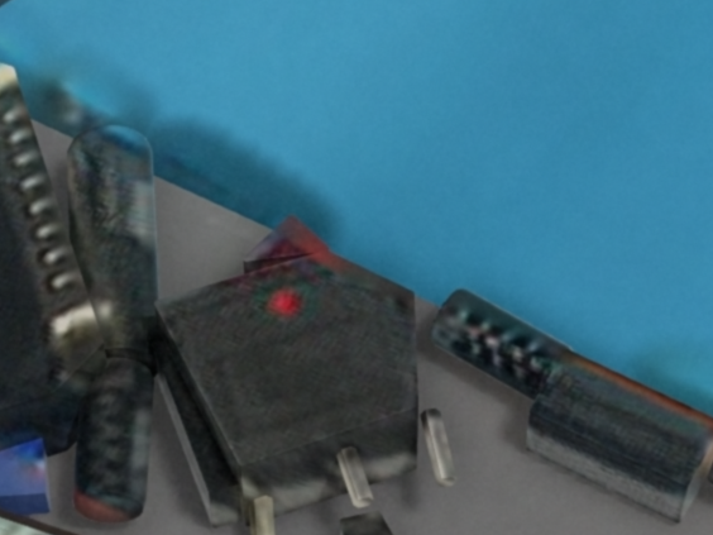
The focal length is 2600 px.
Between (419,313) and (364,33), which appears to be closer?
(419,313)

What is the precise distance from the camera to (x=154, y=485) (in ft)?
0.99

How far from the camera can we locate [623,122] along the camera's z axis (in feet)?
1.09

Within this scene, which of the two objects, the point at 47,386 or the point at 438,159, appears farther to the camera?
the point at 438,159

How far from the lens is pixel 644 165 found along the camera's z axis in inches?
12.92

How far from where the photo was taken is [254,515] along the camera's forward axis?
291mm

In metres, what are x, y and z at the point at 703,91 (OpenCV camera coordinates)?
(0.044, -0.022, 0.334)

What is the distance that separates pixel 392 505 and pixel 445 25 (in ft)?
0.24

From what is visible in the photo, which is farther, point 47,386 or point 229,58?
point 229,58

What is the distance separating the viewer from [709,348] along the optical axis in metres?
0.31

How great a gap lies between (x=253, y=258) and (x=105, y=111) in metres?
0.04

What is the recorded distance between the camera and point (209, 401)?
0.947ft

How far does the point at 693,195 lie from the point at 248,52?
0.198 ft

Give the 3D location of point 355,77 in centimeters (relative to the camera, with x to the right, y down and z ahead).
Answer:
(0.0, -2.4, 33.6)

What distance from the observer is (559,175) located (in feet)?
1.07

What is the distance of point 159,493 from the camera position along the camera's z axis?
30.1 cm

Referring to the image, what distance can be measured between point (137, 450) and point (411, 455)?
1.24 inches
